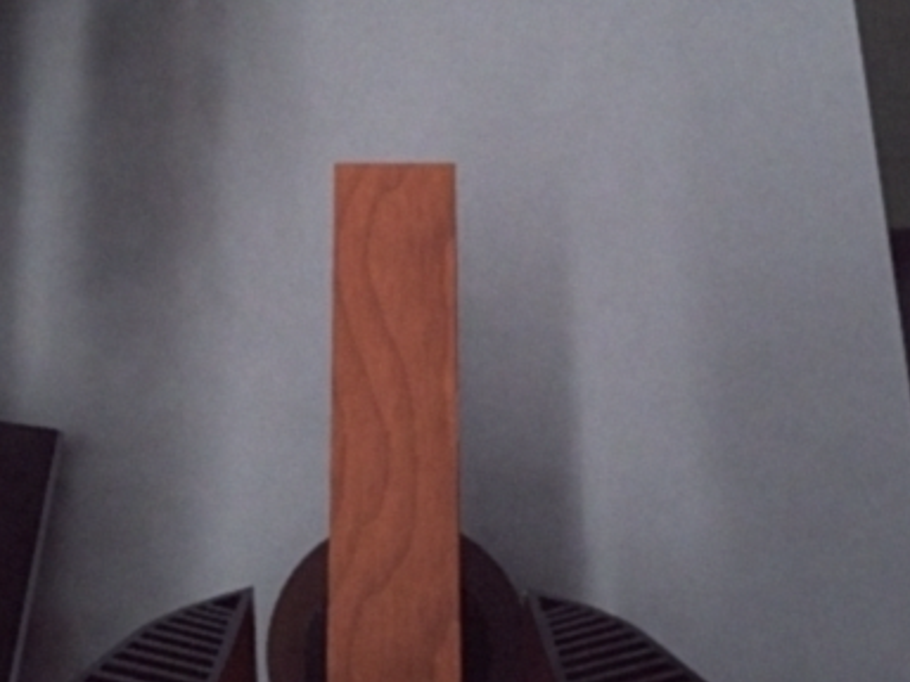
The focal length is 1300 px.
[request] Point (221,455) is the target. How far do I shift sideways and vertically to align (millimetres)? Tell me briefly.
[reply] Just 39 mm left and 2 mm up.
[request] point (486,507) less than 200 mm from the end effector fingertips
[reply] Yes.
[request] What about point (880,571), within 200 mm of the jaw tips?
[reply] Yes.
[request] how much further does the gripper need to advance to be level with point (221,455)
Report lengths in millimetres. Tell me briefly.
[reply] About 88 mm, forward only.
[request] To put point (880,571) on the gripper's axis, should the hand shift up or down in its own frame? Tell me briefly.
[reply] Move down.
